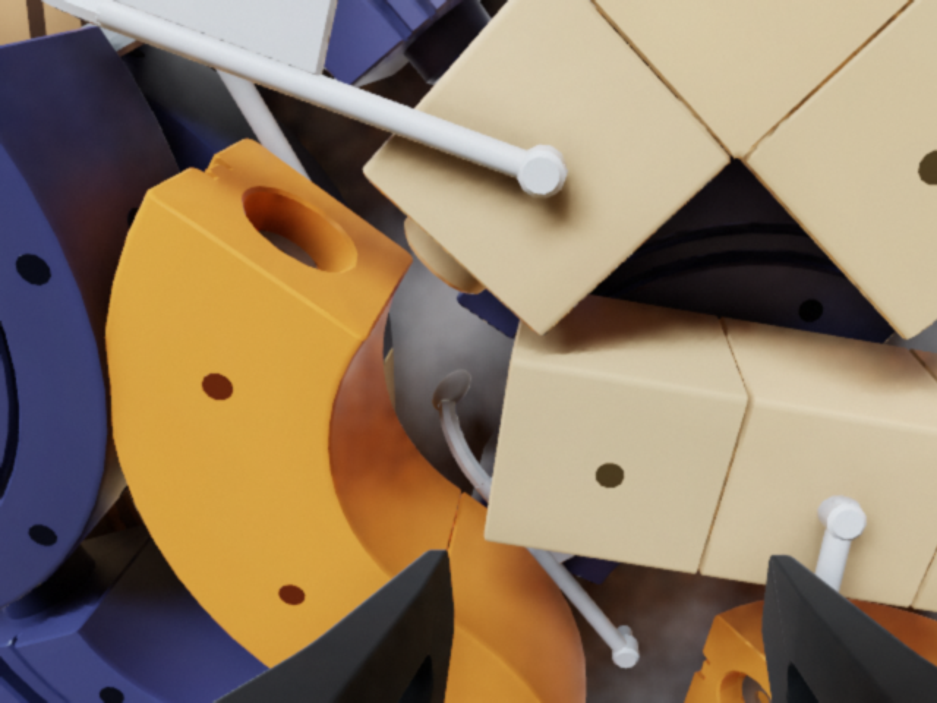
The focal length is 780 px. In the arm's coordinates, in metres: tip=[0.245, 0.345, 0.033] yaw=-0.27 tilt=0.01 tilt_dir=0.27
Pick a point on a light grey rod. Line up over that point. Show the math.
Light grey rod: pixel (622, 642)
Where the gripper would land: (606, 539)
Offset right in the picture ~ 0.004 m
Offset up in the picture ~ -0.052 m
Picture right, in the arm's axes = (cos(yaw), sin(yaw)) = (cos(-0.27), sin(-0.27)) = (0.964, -0.267)
Picture up, in the arm's axes = (-sin(yaw), cos(yaw)) = (0.267, 0.964)
Move = offset right * picture right + offset up * picture up = 0.004 * (0.964, -0.267) + (-0.052) * (0.267, 0.964) = (-0.010, -0.051) m
New position = tip + move = (0.245, 0.345) + (-0.010, -0.051) = (0.235, 0.294) m
Distance to move = sqrt((-0.010)**2 + (-0.051)**2) = 0.052 m
Lined up before moving (within 0.02 m)? 0.052 >= 0.02, so no
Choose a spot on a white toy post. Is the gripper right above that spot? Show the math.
White toy post: pixel (293, 60)
Where the gripper would land: (606, 539)
Offset right in the picture ~ -0.038 m
Offset up in the picture ~ 0.073 m
Picture right, in the arm's axes = (cos(yaw), sin(yaw)) = (cos(-0.27), sin(-0.27)) = (0.964, -0.267)
Picture up, in the arm's axes = (-sin(yaw), cos(yaw)) = (0.267, 0.964)
Move = offset right * picture right + offset up * picture up = -0.038 * (0.964, -0.267) + 0.073 * (0.267, 0.964) = (-0.017, 0.081) m
New position = tip + move = (0.245, 0.345) + (-0.017, 0.081) = (0.228, 0.426) m
Distance to move = sqrt((-0.017)**2 + 0.081**2) = 0.083 m
Lined up (within 0.02 m)? 0.083 >= 0.02, so no
